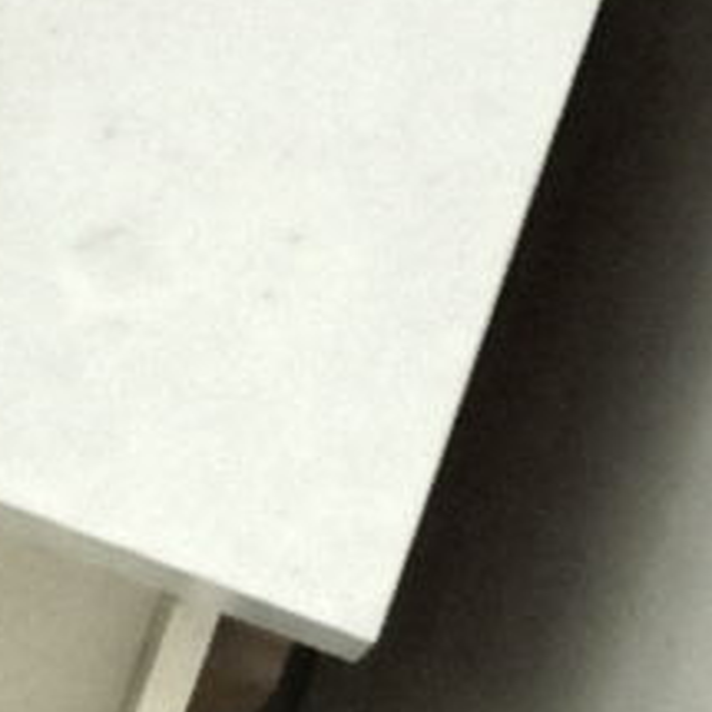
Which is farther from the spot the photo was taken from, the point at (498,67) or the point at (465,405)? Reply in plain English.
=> The point at (465,405) is more distant.
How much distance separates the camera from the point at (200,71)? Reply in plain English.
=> That's 1.20m.
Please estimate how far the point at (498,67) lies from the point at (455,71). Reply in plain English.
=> They're about 0.01m apart.
